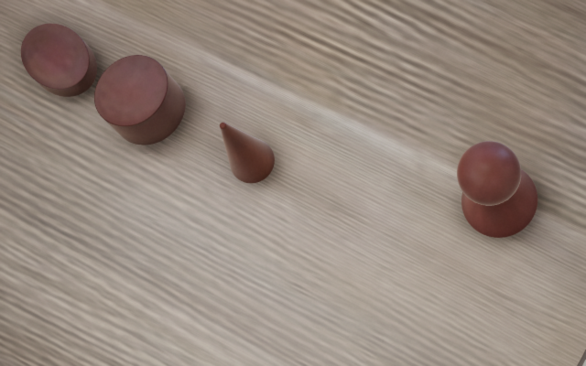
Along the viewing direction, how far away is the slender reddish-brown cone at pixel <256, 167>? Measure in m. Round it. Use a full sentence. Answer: Relative to the camera, the slender reddish-brown cone at pixel <256, 167> sits at a depth of 1.2 m.
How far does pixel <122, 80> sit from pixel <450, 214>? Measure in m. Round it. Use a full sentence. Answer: Measured in 3D, the distance from pixel <450, 214> to pixel <122, 80> is 0.2 m.
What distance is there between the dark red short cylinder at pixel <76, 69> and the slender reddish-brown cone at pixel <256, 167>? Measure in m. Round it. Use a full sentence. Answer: The distance from the dark red short cylinder at pixel <76, 69> to the slender reddish-brown cone at pixel <256, 167> is 0.1 m.
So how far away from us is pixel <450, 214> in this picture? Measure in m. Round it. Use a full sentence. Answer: The distance between the lens and pixel <450, 214> is 1.2 m.
